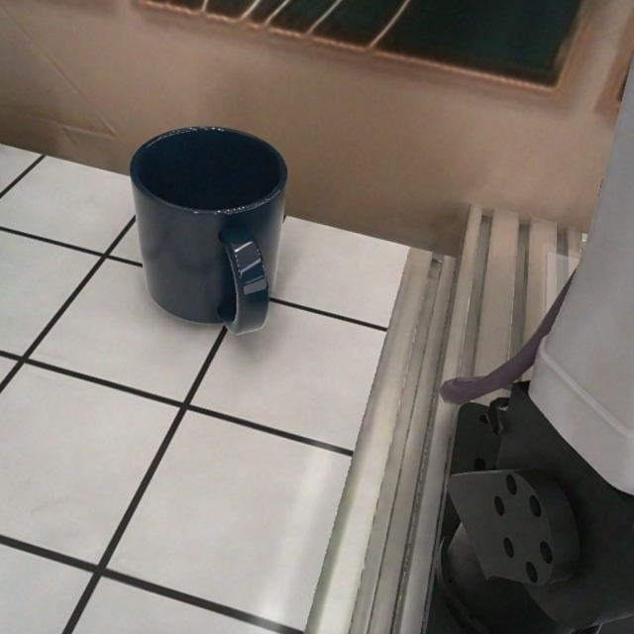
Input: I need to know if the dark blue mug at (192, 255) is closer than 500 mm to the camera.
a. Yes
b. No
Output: a
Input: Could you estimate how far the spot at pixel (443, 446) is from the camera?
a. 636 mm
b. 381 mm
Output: b
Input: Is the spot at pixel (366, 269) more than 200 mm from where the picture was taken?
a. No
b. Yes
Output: b
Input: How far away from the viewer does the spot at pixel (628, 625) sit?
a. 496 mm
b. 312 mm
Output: b
